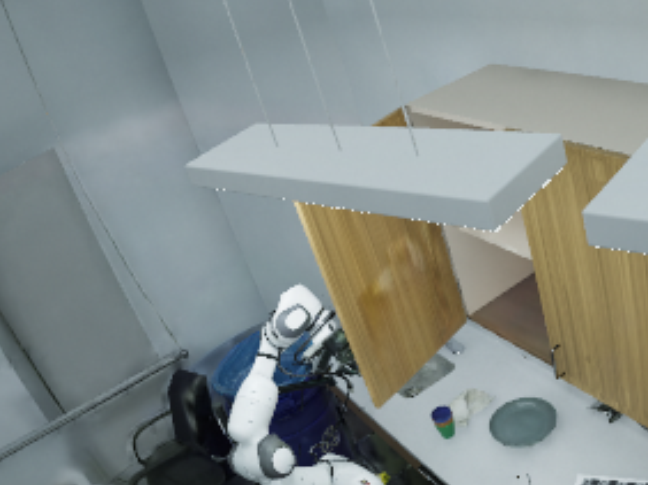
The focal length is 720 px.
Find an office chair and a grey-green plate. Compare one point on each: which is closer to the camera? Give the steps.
Office chair: pixel (173, 472), depth ~ 335.1 cm
Grey-green plate: pixel (513, 414), depth ~ 255.0 cm
Compare the depths: 255.0 < 335.1
Closer to the camera: grey-green plate
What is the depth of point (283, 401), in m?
3.256
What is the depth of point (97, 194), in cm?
318.6
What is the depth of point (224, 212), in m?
3.542
